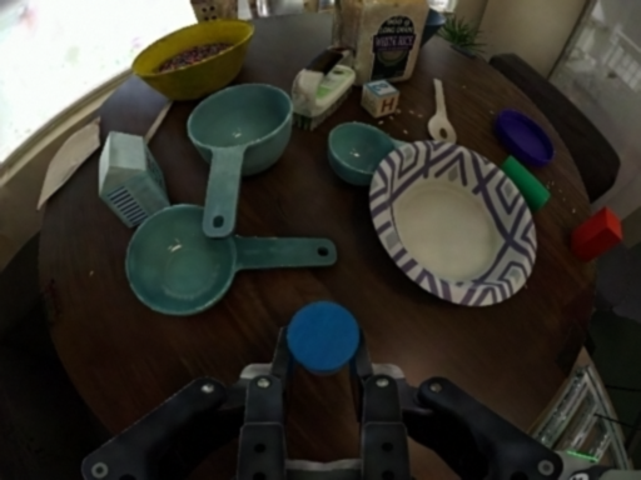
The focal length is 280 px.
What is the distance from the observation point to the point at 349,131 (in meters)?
0.24

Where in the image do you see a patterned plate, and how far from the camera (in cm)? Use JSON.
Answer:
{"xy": [422, 220], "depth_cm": 22.9}

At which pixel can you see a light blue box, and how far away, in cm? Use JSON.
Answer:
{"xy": [138, 198], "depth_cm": 20.1}

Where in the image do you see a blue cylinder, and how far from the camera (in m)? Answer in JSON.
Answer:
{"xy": [328, 340], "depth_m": 0.105}

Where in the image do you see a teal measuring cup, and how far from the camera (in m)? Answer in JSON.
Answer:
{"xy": [242, 129], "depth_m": 0.265}

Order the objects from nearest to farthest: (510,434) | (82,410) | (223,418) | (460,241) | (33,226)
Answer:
(510,434)
(223,418)
(460,241)
(82,410)
(33,226)

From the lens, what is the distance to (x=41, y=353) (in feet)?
2.06

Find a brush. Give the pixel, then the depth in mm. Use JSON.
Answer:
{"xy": [314, 91], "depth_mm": 235}

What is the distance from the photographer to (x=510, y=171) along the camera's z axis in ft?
0.76

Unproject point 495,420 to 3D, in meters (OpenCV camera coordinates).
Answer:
(0.053, 0.055, 0.061)

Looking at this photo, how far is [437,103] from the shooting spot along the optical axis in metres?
0.30

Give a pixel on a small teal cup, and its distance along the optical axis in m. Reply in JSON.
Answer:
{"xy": [356, 153], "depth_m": 0.255}

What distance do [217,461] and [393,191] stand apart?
0.25m

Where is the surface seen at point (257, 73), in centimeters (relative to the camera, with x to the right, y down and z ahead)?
(-8.9, -23.4, 33.5)

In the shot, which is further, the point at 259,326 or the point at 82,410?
the point at 82,410

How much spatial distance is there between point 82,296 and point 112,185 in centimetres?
11.6

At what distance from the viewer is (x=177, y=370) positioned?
172 millimetres

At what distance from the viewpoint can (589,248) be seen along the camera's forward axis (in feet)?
0.64

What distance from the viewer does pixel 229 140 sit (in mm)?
262

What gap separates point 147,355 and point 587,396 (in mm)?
783

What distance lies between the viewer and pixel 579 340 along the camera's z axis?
0.575 feet

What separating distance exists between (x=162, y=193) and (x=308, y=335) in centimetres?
19.2

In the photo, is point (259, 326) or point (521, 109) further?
point (521, 109)
